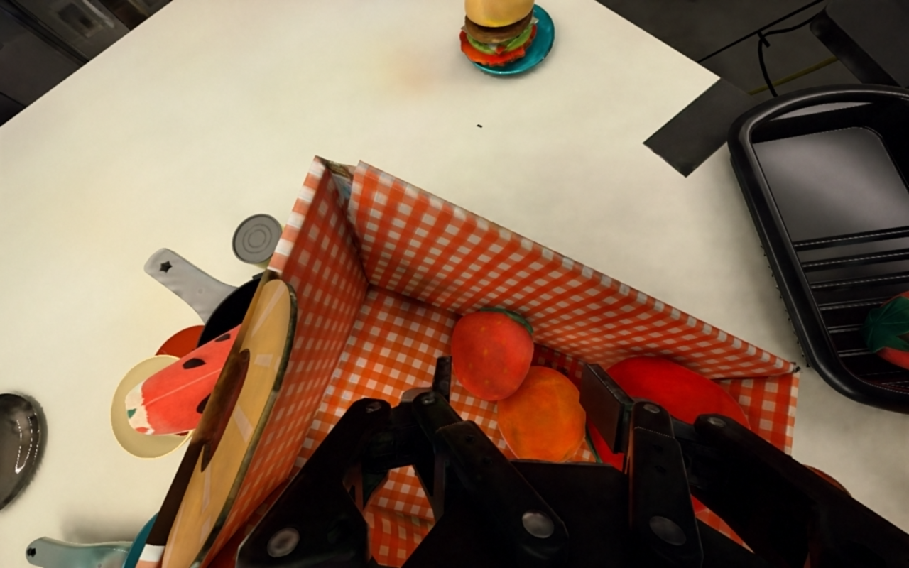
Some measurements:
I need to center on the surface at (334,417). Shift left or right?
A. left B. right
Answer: A
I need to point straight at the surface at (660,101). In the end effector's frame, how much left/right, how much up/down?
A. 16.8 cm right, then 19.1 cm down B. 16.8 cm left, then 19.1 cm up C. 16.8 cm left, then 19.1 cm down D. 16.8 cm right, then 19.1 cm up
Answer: D
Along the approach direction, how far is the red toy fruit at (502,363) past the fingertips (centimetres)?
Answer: 0.5 cm
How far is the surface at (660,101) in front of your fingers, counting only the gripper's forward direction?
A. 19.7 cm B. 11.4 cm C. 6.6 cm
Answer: A
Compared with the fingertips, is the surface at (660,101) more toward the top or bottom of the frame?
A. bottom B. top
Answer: B
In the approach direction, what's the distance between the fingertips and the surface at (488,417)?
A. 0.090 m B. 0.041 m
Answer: B
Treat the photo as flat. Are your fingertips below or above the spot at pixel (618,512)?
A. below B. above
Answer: B
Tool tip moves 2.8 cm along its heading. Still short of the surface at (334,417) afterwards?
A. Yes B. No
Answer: B
